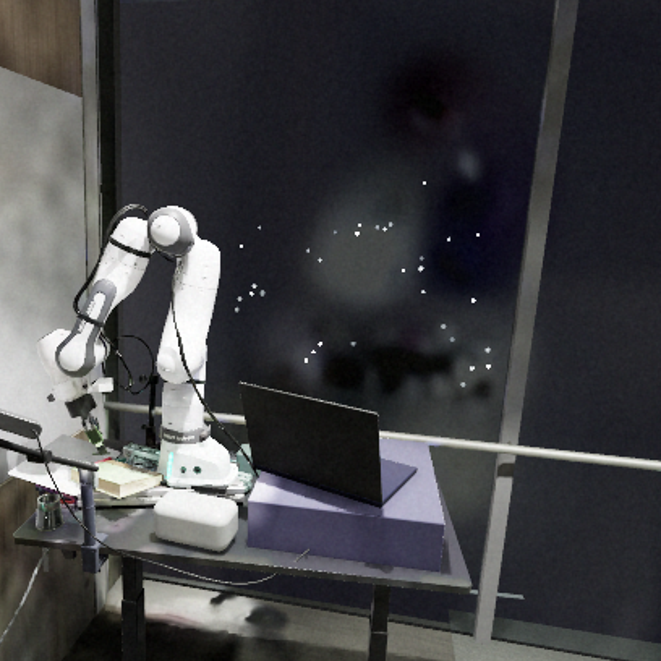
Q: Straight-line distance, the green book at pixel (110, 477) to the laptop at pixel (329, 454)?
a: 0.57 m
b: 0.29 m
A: a
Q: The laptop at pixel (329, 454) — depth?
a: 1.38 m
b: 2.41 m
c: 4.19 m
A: a
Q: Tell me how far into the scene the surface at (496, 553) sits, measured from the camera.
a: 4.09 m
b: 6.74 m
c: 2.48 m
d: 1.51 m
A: c
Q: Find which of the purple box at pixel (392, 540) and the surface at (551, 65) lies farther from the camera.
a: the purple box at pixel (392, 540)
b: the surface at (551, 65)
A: b
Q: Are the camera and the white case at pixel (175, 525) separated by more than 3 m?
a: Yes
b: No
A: b
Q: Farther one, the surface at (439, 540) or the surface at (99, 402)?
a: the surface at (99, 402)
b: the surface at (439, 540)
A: a
